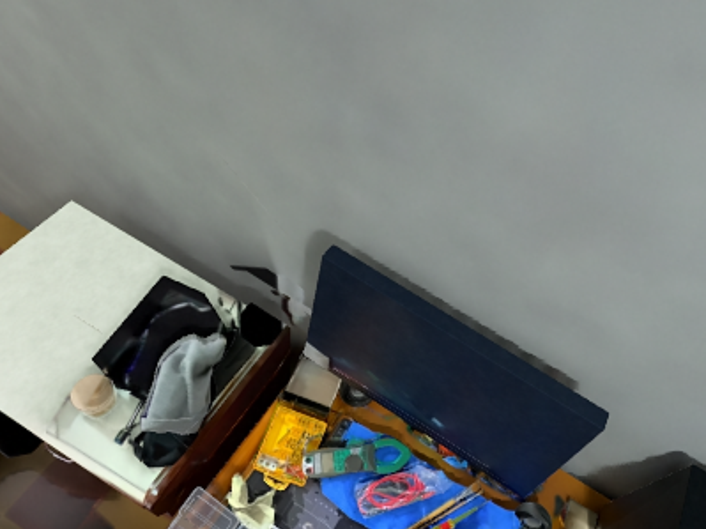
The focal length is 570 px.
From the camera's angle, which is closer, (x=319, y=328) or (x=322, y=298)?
(x=322, y=298)

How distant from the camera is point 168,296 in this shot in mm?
1256

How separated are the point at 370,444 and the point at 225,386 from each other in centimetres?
32.5

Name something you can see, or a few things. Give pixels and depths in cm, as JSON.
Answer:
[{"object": "jar", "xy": [99, 390], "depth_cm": 116.4}, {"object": "desk monitor", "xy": [508, 441], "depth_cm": 99.7}, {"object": "clamp meter", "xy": [317, 462], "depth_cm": 114.2}]

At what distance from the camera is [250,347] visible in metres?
1.290

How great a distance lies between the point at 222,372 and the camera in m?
1.254

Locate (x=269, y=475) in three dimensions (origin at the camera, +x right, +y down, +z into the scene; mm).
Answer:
(-156, 413, 1171)

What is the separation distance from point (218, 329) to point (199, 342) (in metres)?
0.113

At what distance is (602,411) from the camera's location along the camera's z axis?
856mm

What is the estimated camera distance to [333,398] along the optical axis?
4.133 feet

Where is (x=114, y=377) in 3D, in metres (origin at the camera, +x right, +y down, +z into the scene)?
(-0.457, 0.221, 1.194)

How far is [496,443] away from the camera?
3.356 feet

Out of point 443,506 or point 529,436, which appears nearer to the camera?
point 529,436

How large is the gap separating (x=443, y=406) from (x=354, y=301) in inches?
10.12

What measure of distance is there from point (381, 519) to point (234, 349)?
18.16 inches

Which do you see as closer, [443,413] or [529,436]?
[529,436]

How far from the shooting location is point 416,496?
1.114 meters

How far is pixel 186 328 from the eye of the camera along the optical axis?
1.242 metres
